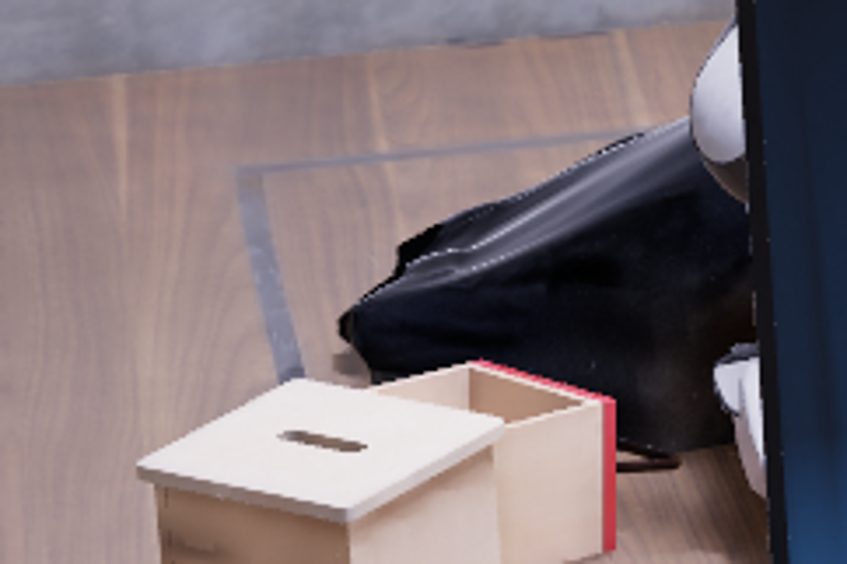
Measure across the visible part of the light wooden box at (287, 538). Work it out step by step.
Actual span ≈ 18.7 cm
Edge pixels: (161, 546), (496, 525)
Apparent span = √((496 - 161)² + (546 - 525)²) = 336 px
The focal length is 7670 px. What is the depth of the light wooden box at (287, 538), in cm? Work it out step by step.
Depth = focal length × actual span / apparent span = 7670 × 18.7 / 336 = 426.9 cm
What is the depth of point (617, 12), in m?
5.253
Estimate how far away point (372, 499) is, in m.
4.158
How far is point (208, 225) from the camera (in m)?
4.928
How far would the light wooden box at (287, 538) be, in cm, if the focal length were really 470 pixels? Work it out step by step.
Depth = focal length × actual span / apparent span = 470 × 18.7 / 336 = 26.2 cm
